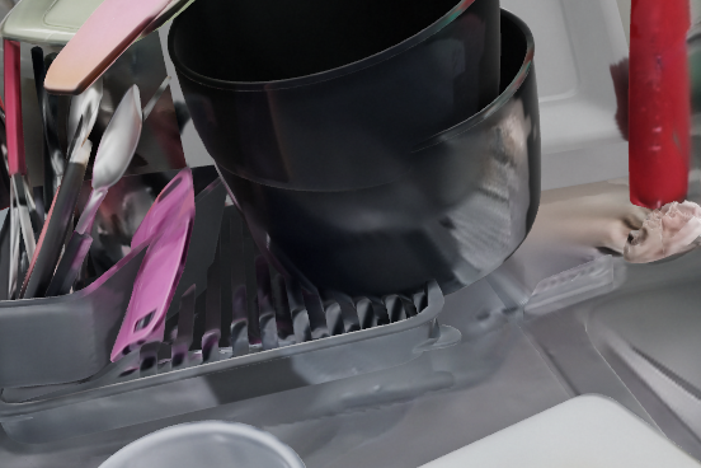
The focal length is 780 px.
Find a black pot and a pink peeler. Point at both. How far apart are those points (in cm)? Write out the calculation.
Black pot: pixel (318, 83), depth ≈ 38.1 cm
Pink peeler: pixel (163, 215), depth ≈ 46.3 cm
Difference in the image plane ≈ 11.4 cm
Depth difference = 46.3 − 38.1 = 8.2 cm
Straight-line distance = √(difference in the image plane² + depth difference²) = √(11.4² + 8.2²) = 14.0 cm
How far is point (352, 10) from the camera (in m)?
0.575
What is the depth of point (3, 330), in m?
0.395
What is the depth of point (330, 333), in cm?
41.7
